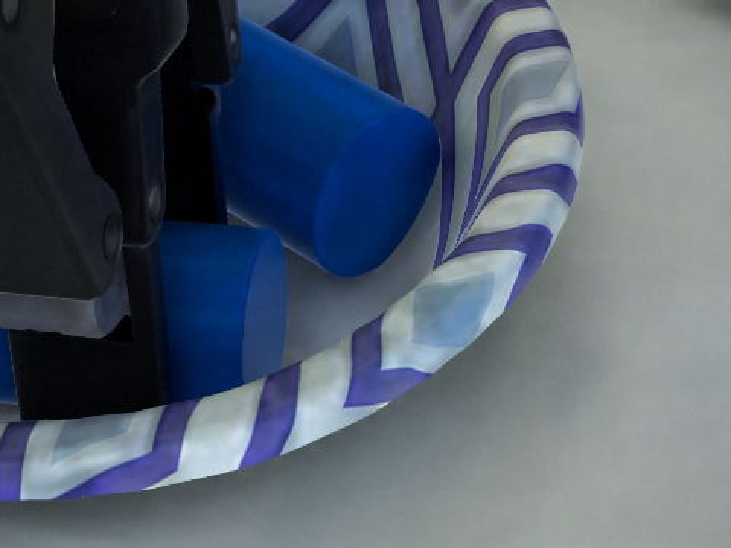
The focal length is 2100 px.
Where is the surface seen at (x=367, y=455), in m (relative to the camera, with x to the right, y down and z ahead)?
(0.000, 0.027, 0.313)

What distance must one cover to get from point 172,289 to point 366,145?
0.141 ft

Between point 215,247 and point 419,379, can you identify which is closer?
point 419,379

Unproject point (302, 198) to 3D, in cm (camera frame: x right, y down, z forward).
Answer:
(-1.0, -1.2, 32.2)

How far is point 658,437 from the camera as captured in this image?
0.31m

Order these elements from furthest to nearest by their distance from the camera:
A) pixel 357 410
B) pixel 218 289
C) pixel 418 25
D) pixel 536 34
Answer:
pixel 418 25, pixel 536 34, pixel 218 289, pixel 357 410

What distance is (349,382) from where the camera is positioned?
0.27m

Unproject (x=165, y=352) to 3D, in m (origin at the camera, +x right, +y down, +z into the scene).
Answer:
(-0.028, 0.011, 0.295)

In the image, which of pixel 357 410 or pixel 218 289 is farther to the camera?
pixel 218 289

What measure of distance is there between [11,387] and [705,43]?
151 millimetres

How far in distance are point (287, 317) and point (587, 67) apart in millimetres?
84

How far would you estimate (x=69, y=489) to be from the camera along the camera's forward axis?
0.880ft

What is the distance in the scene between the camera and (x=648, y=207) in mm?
352

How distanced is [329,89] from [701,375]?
7.3cm

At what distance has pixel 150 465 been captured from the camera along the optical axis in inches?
10.54

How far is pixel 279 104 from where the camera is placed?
0.33m

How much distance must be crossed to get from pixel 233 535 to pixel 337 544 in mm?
15

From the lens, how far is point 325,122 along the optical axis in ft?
1.06

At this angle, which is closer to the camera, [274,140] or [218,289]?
[218,289]

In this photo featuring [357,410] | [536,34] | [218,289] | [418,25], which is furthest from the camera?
[418,25]

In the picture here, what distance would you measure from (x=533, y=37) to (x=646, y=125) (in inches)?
2.03

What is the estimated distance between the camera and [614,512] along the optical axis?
0.990 ft

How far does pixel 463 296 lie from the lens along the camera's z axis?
0.28 m
